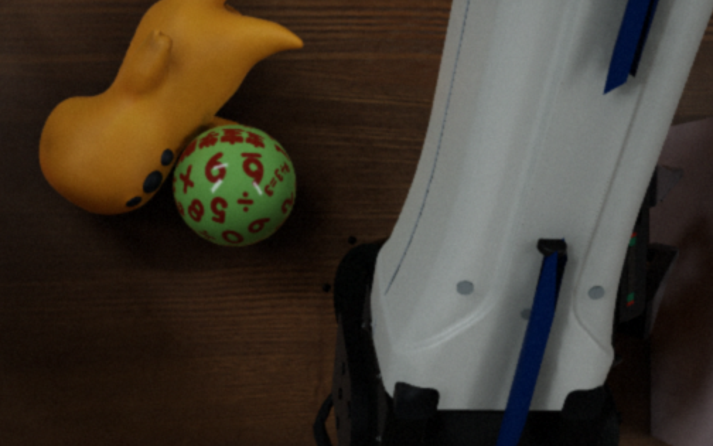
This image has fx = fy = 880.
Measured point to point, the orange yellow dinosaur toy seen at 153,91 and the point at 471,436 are 0.265 meters apart.
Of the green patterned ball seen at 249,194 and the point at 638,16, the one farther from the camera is the green patterned ball seen at 249,194.
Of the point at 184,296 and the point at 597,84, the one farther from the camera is the point at 184,296.
